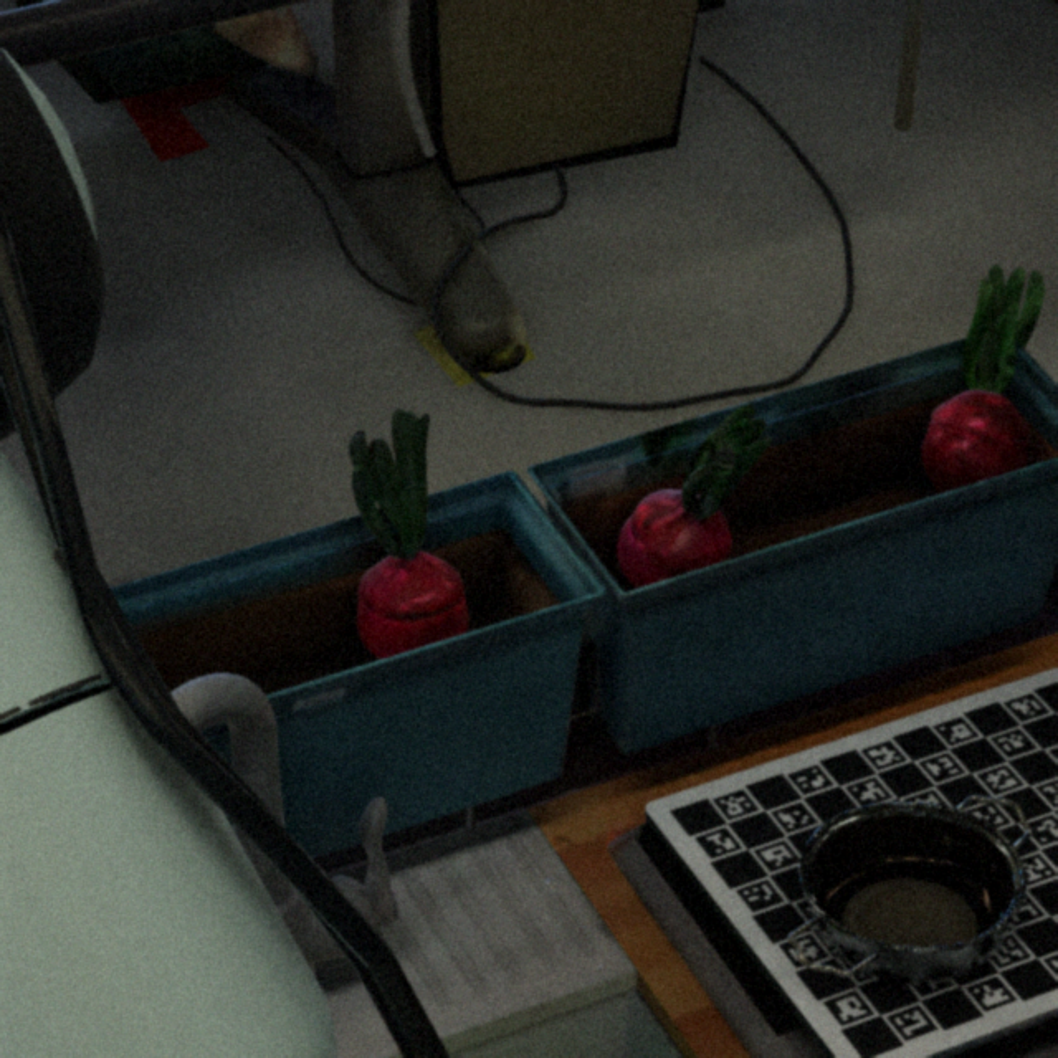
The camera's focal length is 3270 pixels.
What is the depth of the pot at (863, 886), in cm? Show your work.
Real size ≈ 10.0 cm
Opposite edges: (798, 873), (1024, 898)
Size in pixels = √((1024 − 798)² + (898 − 873)²) = 227 px
Distance = focal length × real size ÷ size in pixels = 3270 × 10.0 ÷ 227 = 144.1 cm
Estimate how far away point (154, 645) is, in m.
1.471
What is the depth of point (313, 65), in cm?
300.4
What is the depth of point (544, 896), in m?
1.542
